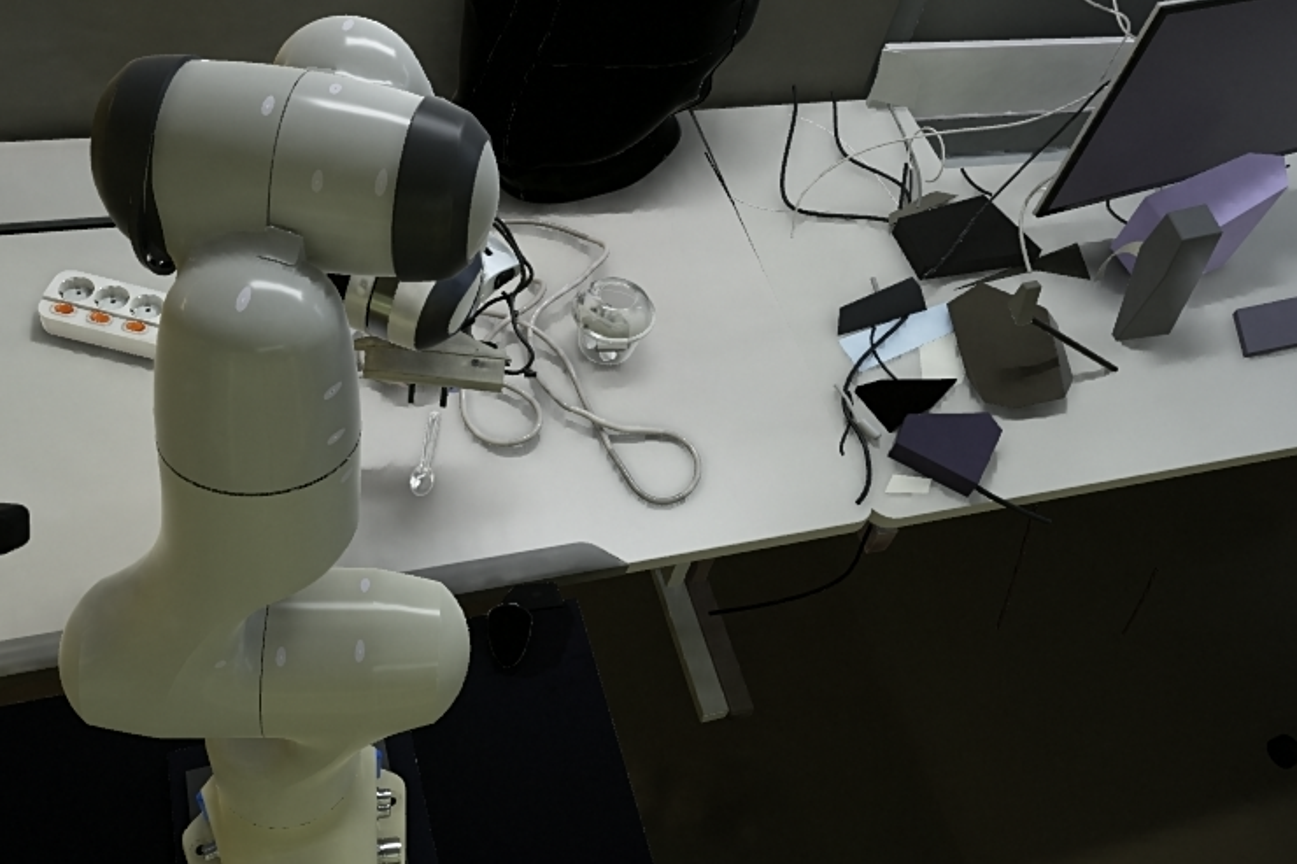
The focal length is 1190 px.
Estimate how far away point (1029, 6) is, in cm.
192.6
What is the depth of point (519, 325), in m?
1.496
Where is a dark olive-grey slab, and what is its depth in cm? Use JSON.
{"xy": [1019, 356], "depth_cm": 162.8}
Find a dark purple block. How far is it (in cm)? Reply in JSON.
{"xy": [954, 458], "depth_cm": 148.6}
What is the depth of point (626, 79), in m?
1.539
